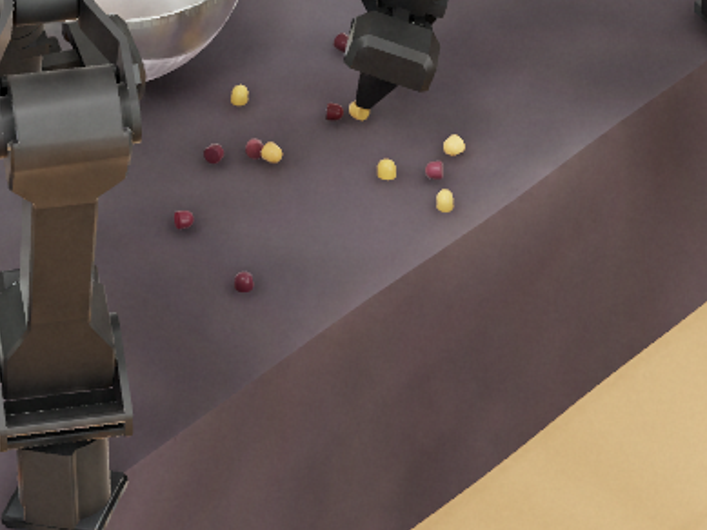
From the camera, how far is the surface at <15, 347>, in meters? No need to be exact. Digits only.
2.6
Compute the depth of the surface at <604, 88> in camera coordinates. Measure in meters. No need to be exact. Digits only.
3.1
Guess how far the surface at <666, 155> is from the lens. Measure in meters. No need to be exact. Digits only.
3.2
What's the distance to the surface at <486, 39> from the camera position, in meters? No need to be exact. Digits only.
3.2
